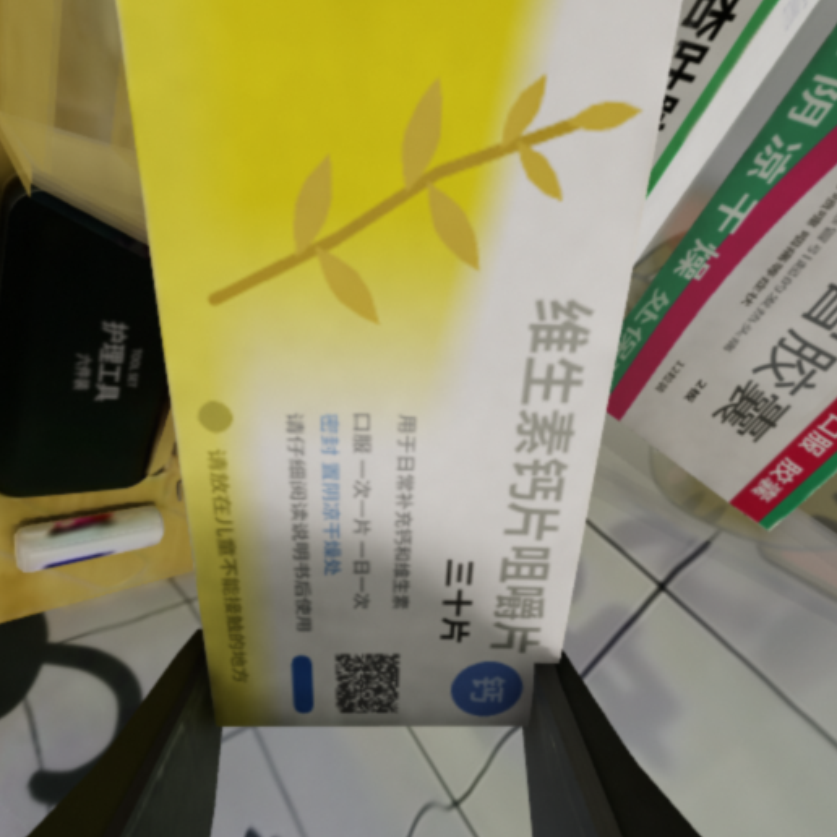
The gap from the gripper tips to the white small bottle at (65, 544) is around 31.0 centimeters.
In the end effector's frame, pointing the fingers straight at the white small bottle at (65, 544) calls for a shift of 21.1 centimeters left and 10.6 centimeters down.
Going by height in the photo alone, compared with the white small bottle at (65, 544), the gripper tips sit lower.
